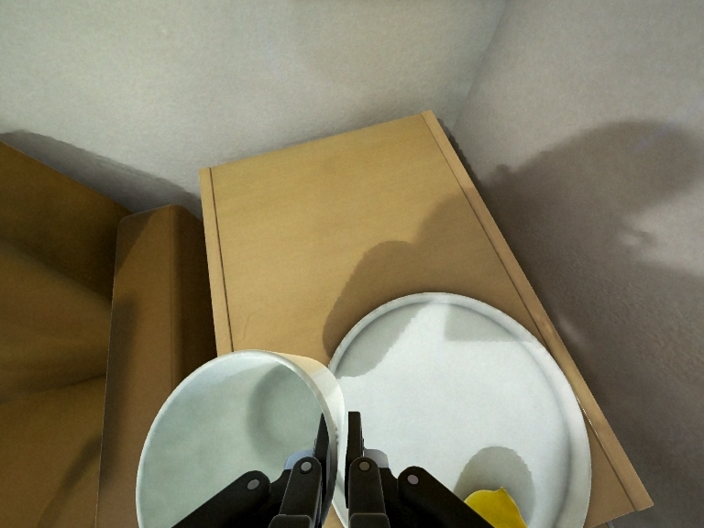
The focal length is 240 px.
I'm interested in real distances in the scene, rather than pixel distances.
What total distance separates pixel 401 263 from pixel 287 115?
0.989 ft

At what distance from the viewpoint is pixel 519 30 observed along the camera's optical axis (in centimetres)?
32.2

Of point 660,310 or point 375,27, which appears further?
point 375,27

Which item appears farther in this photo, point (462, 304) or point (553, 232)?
point (553, 232)

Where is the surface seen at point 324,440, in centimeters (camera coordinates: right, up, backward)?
(-1.3, -8.3, -11.2)

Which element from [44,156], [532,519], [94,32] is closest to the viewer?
[532,519]

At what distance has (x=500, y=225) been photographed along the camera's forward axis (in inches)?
18.10

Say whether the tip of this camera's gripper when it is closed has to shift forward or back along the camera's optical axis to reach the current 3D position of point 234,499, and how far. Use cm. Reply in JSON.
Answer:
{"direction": "back", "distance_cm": 5.7}

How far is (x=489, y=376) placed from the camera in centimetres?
26.0

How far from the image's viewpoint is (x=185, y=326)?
35.5 cm

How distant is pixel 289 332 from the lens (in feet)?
0.952

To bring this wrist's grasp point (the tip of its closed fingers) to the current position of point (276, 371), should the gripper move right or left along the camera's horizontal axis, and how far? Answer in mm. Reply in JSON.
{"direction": "left", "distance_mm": 57}

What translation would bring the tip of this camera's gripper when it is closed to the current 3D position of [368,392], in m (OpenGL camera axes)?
(0.024, -0.045, -0.121)

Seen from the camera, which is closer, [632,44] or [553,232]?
[632,44]

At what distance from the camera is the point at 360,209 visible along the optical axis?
13.48 inches

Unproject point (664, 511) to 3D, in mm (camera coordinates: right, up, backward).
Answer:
(415, -330, -315)

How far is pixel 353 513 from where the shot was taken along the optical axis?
7.6 centimetres

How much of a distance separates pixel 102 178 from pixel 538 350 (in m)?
0.669

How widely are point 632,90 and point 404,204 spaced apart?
0.244 meters

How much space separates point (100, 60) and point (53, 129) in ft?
0.425

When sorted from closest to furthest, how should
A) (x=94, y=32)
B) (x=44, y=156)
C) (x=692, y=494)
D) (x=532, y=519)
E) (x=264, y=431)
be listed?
(x=264, y=431)
(x=532, y=519)
(x=94, y=32)
(x=692, y=494)
(x=44, y=156)

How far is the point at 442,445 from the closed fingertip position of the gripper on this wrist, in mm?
168

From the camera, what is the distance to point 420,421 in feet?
0.815

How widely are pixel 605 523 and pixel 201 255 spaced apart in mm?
656

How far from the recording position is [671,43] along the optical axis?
20.3 cm

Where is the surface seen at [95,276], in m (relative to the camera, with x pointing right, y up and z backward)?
(-0.384, -0.019, -0.354)

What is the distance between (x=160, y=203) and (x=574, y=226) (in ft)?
2.302
